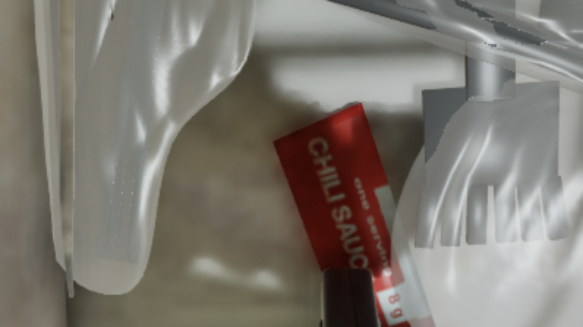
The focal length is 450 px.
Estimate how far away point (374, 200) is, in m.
0.120
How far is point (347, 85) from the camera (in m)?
0.117
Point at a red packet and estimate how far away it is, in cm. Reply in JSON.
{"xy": [333, 167], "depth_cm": 11.8}
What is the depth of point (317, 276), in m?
0.127
